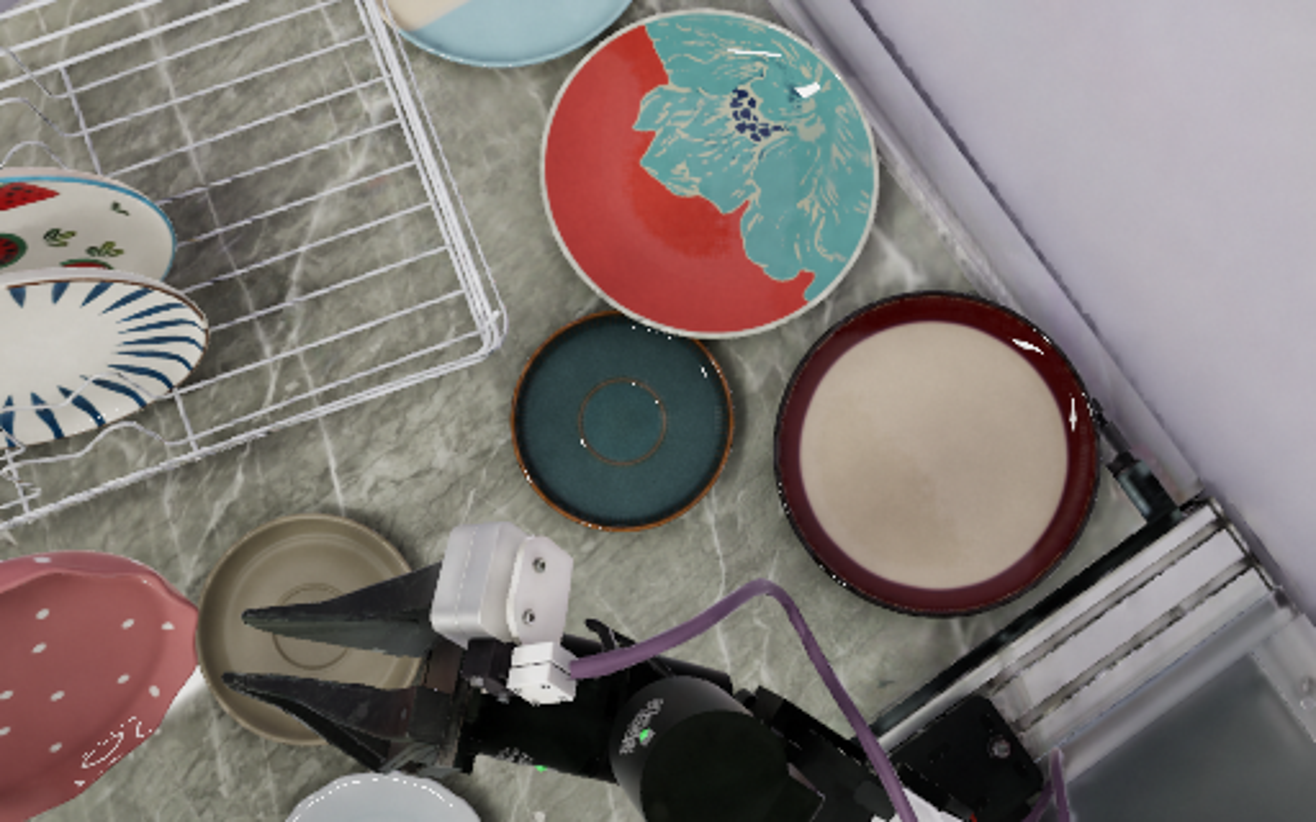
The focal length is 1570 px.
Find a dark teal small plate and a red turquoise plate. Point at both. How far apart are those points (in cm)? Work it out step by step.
Dark teal small plate: pixel (638, 396), depth ≈ 100.5 cm
Red turquoise plate: pixel (679, 119), depth ≈ 102.0 cm
Offset across the image ≈ 18.2 cm
Depth offset = 102.0 - 100.5 = 1.5 cm
Straight-line distance = √(offset across the image² + depth offset²) = √(18.2² + 1.5²) = 18.3 cm
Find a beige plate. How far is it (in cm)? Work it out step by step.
Pixel: (931, 476)
Edges: (820, 336), (1053, 569)
Size in the image = √((1053 - 820)² + (569 - 336)²) = 330 px
Physical size ≈ 20.7 cm
Depth = focal length · physical size / size in the image = 1570 · 20.7 / 330 = 98.5 cm
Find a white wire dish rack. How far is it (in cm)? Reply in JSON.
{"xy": [320, 412], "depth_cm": 89.7}
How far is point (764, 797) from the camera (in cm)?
58.7
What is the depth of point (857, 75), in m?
1.066
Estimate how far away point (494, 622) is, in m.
0.557
